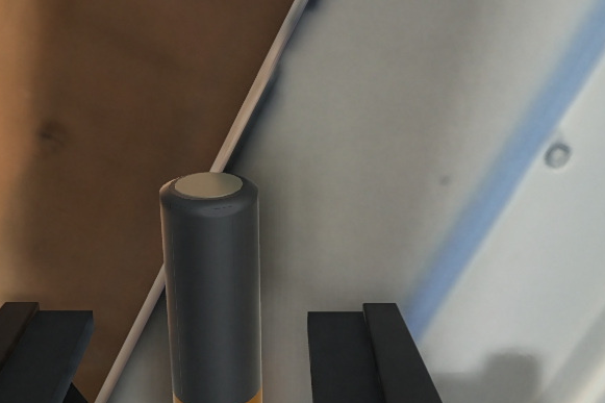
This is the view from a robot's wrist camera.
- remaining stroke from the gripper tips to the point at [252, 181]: 1.3 centimeters
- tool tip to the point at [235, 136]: 3.5 centimeters
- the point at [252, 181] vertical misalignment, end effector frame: 2.5 centimeters up
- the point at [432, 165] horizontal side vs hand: right
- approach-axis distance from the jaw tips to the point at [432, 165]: 1.7 centimeters
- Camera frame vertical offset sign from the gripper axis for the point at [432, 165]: up
